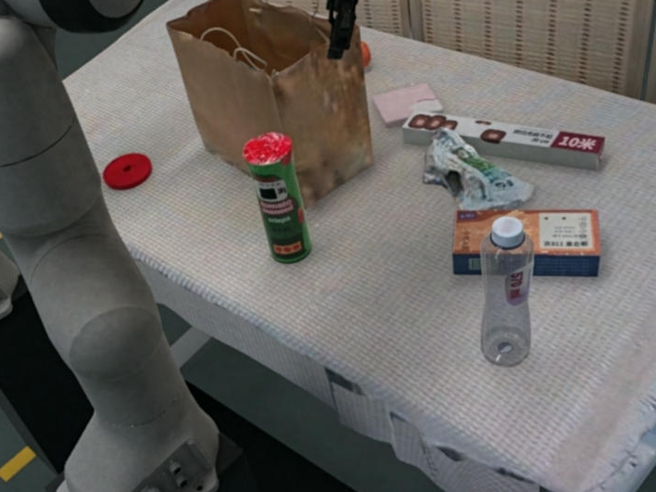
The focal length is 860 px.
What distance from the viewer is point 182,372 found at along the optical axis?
6.998 feet

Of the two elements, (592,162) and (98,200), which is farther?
(592,162)

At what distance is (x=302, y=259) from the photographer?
134.3 cm

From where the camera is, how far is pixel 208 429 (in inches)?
42.69

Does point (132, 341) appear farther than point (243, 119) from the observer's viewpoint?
No

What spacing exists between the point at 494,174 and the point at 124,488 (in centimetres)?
74.8

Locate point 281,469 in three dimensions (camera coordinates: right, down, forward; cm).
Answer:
(-9.5, 45.4, 174.0)

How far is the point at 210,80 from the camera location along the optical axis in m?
1.411

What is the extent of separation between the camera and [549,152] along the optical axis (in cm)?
140.7

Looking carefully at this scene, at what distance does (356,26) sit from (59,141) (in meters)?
0.703

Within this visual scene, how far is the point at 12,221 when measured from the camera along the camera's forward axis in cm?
75.1

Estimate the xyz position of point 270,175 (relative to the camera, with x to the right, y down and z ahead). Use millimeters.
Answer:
(-82, -99, 1214)

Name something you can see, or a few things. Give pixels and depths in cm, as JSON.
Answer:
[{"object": "light blue crumpled packet", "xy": [504, 189], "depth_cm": 136.9}, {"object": "long white box", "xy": [578, 153], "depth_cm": 138.7}, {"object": "clear plastic bottle", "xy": [500, 279], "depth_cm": 103.6}, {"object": "green chips can", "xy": [282, 180], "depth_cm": 122.8}]

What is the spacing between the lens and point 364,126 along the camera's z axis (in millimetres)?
1427

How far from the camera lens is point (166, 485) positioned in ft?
3.394

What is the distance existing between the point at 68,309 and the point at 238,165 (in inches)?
30.04

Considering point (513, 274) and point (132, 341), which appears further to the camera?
point (513, 274)

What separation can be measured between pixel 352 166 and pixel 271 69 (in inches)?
9.96
